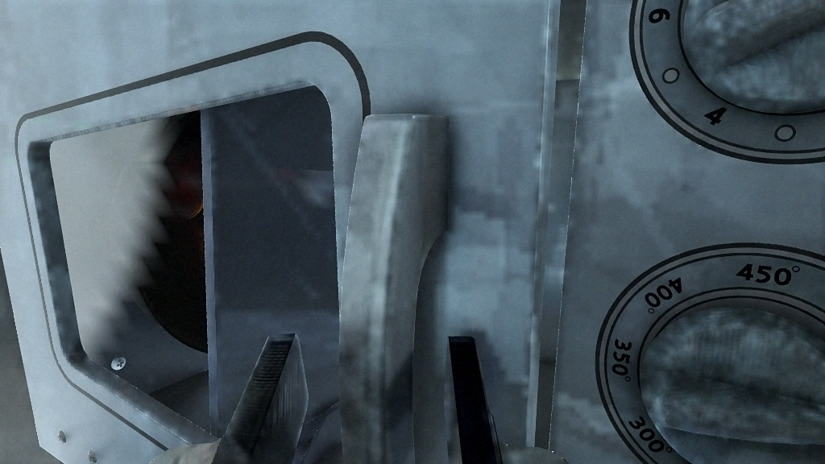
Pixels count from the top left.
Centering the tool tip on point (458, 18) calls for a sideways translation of 0.7 inches right.
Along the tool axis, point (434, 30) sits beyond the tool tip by 1.1 inches.
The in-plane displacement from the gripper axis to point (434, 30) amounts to 0.5 inches right and 2.8 inches up.
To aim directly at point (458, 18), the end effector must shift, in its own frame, up.
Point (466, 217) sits 1.6 inches from the gripper's fingertips.
